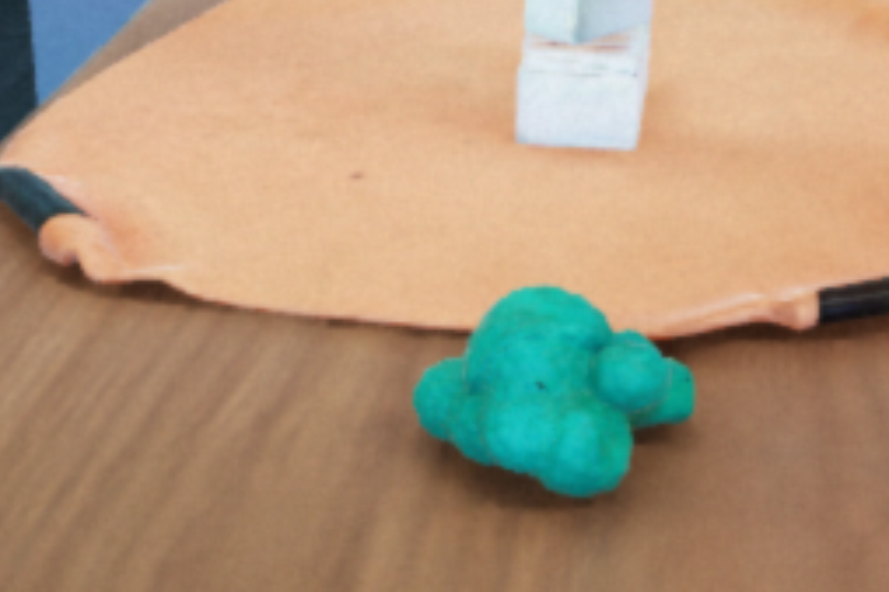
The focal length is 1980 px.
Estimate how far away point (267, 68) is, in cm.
63.3
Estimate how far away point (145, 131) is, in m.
0.576
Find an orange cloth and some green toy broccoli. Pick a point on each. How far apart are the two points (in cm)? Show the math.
Orange cloth: at (838, 124), depth ≈ 60.7 cm
Green toy broccoli: at (575, 418), depth ≈ 38.9 cm
Offset in the image plane ≈ 9.8 cm
Depth offset = 60.7 − 38.9 = 21.8 cm
Straight-line distance = √(offset in the image plane² + depth offset²) = √(9.8² + 21.8²) = 23.9 cm
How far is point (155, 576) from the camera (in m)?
0.367
